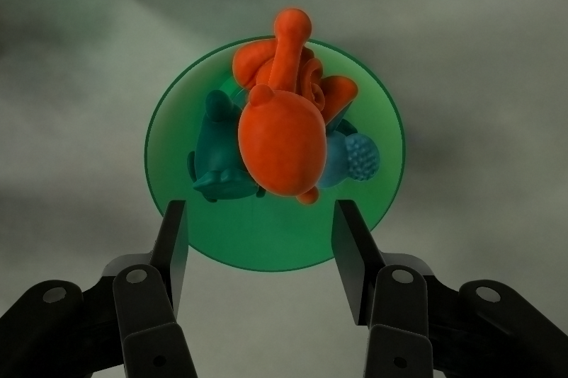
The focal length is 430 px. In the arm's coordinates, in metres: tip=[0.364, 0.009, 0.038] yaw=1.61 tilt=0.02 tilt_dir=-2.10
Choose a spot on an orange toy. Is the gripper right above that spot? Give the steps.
Orange toy: pixel (287, 107)
Spot straight below the gripper: (258, 178)
Gap right in the image: about 0.012 m
Gap up in the image: about 0.031 m
Image right, in the arm's axes = (cos(yaw), sin(yaw)) = (cos(1.61), sin(1.61)) = (-0.039, 0.999)
Image up, in the arm's axes = (-sin(yaw), cos(yaw)) = (-0.999, -0.039)
Move = gap right * image right + gap up * image up = 0.012 * (-0.039, 0.999) + 0.031 * (-0.999, -0.039) = (-0.031, 0.011) m
New position = tip + move = (0.364, 0.009) + (-0.031, 0.011) = (0.333, 0.020) m
Distance to move = sqrt((-0.031)^2 + 0.011^2) = 0.033 m
Lined up (within 0.02 m)? 0.033 >= 0.02, so no
